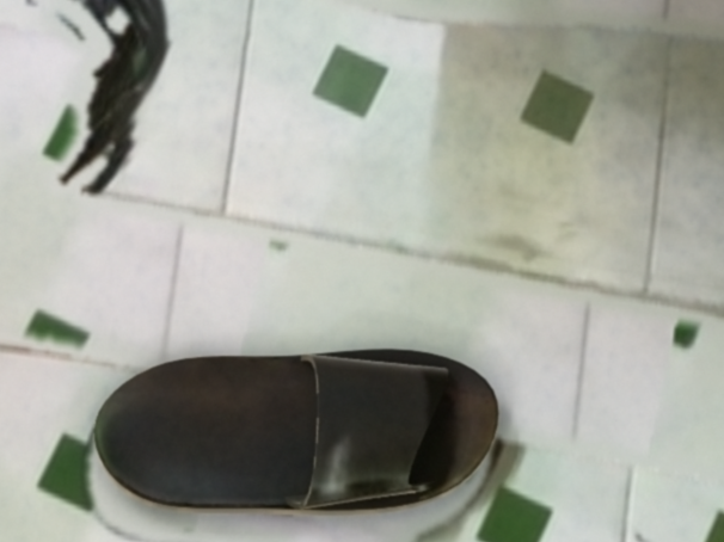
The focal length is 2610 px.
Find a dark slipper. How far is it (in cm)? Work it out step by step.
Location: (407, 439)
Edges: (94, 443), (498, 426)
Apparent size = sqrt((498 - 94)**2 + (443 - 426)**2) = 404 px
Real size ~ 28.6 cm
Depth = focal length * real size / apparent size = 2610 * 28.6 / 404 = 184.8 cm
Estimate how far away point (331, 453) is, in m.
1.804
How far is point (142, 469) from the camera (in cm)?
183.5
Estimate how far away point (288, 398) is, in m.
1.854
